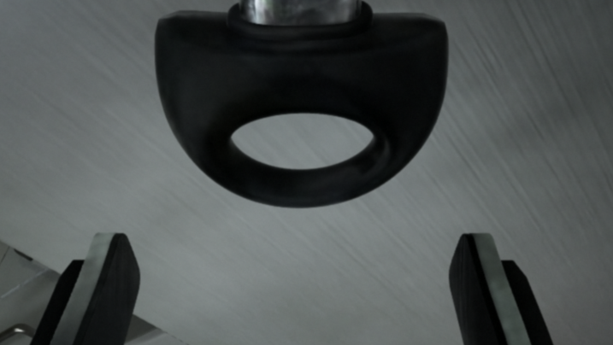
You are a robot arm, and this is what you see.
- How far away does point (156, 42) sit from the point where this was shot in centimetres?
= 13.9
- For the log: distance between point (44, 67) and point (185, 209) in centimetres?
= 11.4
- Please tell me the depth of point (185, 209) as seen from the camera. [centimetres]
= 32.0
- What's the camera depth reading for point (126, 149) in centimetres?
= 28.7
- I want to know how far point (428, 154) is from the camera. [centimetres]
= 29.1
- Looking at this photo, what's the depth of point (53, 119) in centimetres?
= 27.3
- distance from camera to point (605, 11) in centimetres?
= 23.5
- From this vantage point, how far off is point (44, 67) in centimetres?
= 25.2
